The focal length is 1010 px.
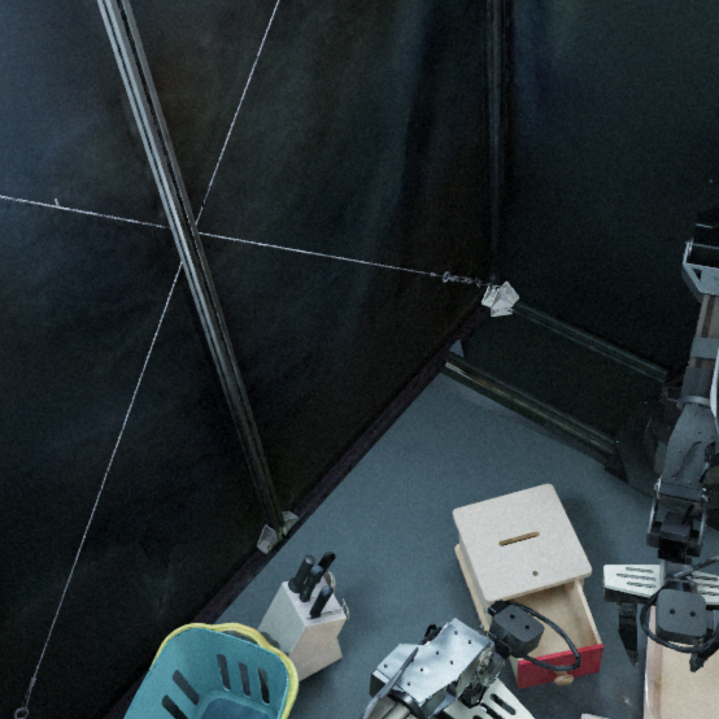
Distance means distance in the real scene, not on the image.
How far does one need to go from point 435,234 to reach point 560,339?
344 millimetres

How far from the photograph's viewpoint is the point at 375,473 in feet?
5.369

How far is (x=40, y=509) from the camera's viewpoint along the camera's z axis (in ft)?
3.664

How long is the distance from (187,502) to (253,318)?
0.267m

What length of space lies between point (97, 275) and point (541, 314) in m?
0.970

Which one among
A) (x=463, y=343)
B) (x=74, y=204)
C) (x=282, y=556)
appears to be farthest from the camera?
(x=463, y=343)

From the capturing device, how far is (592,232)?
5.195 feet

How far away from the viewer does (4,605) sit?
44.89 inches

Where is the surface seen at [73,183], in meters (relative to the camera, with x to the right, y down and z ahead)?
(-0.273, -0.168, 0.944)

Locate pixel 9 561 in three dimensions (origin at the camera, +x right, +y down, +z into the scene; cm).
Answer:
(-38.5, 22.1, 111.4)

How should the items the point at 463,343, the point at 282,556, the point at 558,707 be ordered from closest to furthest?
the point at 558,707, the point at 282,556, the point at 463,343

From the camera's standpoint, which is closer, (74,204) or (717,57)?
(74,204)

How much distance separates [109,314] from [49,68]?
0.290 m

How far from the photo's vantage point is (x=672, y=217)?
1.505 m

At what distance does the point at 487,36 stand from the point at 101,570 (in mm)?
889

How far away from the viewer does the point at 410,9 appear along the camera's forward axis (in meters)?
1.260

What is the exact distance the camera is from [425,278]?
1615 mm

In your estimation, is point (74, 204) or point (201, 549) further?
point (201, 549)

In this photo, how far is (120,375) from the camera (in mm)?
1124

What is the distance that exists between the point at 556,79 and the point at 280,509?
0.737 meters

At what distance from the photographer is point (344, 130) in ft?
4.135

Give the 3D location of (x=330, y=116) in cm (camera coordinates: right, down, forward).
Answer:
(-3.6, -29.9, 122.3)

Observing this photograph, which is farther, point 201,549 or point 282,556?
point 282,556
